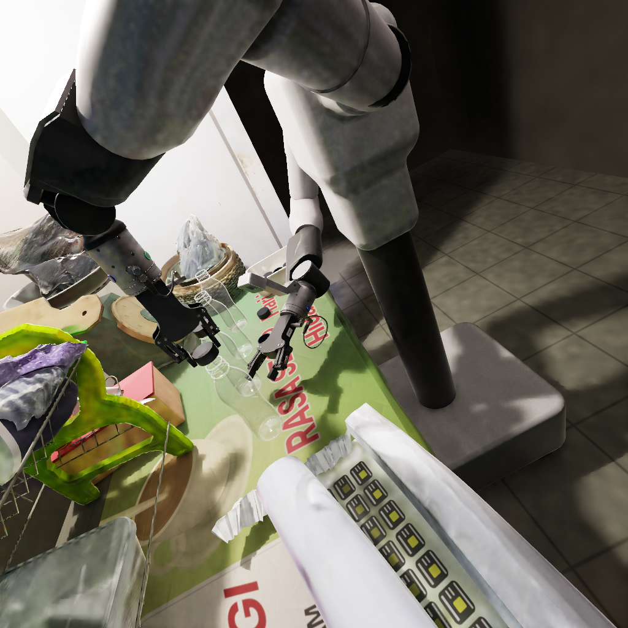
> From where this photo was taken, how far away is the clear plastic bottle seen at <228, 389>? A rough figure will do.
59 cm
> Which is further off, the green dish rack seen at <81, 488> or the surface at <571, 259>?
the surface at <571, 259>
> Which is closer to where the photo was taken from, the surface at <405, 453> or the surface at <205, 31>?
the surface at <205, 31>
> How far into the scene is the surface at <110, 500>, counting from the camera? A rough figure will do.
74 cm
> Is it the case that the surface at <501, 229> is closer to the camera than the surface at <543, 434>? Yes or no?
no
